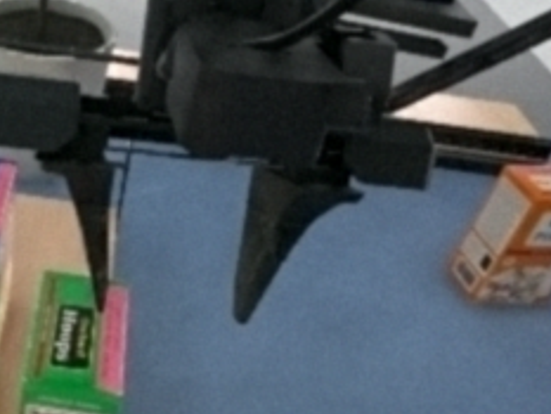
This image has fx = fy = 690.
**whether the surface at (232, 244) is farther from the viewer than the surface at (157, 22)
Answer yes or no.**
Yes.

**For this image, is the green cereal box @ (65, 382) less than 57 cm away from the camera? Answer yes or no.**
Yes.

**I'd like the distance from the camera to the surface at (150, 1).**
27.7 cm.

